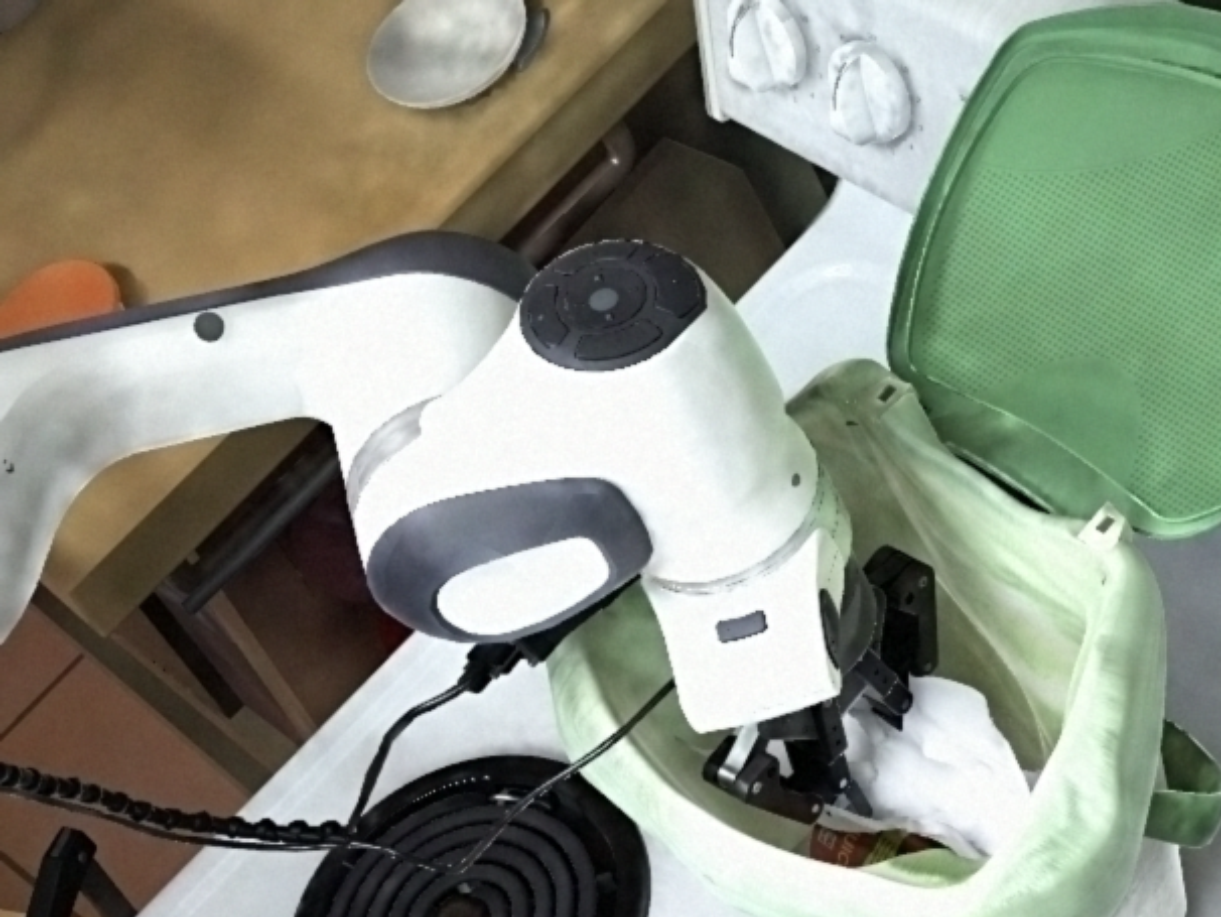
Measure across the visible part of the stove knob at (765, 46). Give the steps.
Real size ~ 3.7 cm
Endpoints: (729, 46), (803, 46)
Size in pixels = 803 - 729 = 74 px
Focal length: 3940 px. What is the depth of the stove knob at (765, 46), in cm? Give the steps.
Distance from the camera = focal length * real size / size in pixels = 3940 * 3.7 / 74 = 197.0 cm
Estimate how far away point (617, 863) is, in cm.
190.9
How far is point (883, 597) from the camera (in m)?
1.698
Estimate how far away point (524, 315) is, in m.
1.506
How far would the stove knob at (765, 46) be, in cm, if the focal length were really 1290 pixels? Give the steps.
Distance from the camera = focal length * real size / size in pixels = 1290 * 3.7 / 74 = 64.5 cm
